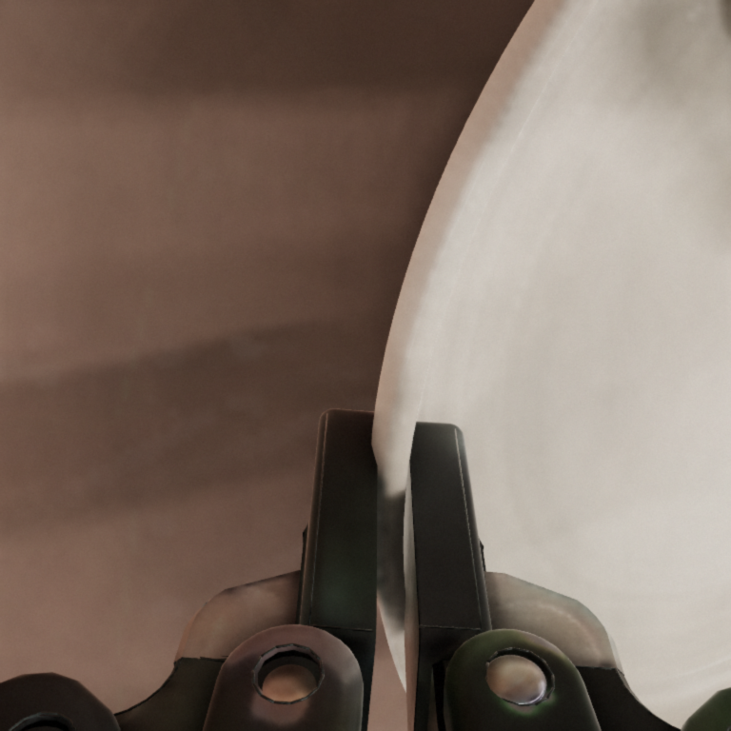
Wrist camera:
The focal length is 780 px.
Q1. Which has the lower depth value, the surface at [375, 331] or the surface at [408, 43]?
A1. Checking the surface at [375, 331] against the surface at [408, 43], the one with less depth is the surface at [408, 43].

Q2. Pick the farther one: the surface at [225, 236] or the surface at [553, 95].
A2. Seen from the camera, of the surface at [225, 236] and the surface at [553, 95] the further one is the surface at [225, 236].

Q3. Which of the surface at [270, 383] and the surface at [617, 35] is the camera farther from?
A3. Between the surface at [270, 383] and the surface at [617, 35], the more distant from the lens is the surface at [270, 383].

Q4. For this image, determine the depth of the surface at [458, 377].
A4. Judging by eye, the surface at [458, 377] is 0.115 metres from the camera.

